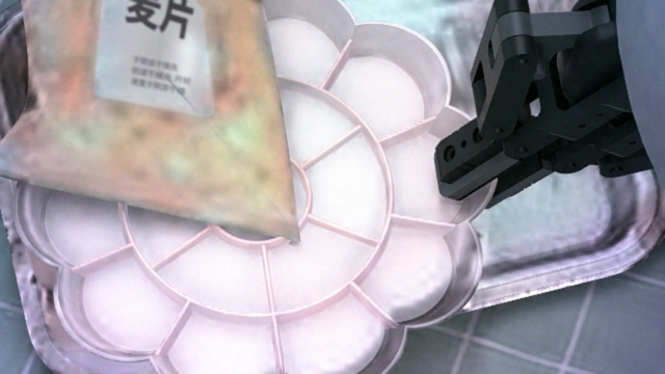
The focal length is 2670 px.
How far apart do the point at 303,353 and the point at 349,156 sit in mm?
82

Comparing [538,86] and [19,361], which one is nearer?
[538,86]

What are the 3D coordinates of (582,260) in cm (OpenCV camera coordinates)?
(9.5, 2.8, 101.0)

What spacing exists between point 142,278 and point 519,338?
14.7cm

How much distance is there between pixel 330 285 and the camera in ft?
3.19

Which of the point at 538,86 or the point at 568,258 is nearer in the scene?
the point at 538,86

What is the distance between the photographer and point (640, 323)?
101.2 centimetres

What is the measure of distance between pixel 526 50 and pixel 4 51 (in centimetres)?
25.9

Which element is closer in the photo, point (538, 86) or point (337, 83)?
point (538, 86)

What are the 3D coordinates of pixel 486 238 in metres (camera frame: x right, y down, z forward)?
(0.060, 0.020, 1.029)

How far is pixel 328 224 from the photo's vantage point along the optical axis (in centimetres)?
97.8

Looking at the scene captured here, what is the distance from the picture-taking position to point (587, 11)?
903mm

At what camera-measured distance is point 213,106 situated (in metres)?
0.98

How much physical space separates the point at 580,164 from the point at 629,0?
23.95 inches

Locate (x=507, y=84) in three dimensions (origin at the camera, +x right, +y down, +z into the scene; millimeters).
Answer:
(60, -35, 908)

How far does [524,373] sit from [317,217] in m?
0.10

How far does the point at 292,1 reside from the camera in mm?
1019

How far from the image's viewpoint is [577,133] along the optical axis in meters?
0.94

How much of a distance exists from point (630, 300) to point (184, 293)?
17.4 centimetres

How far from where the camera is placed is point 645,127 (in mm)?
366

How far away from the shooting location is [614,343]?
100.8 centimetres
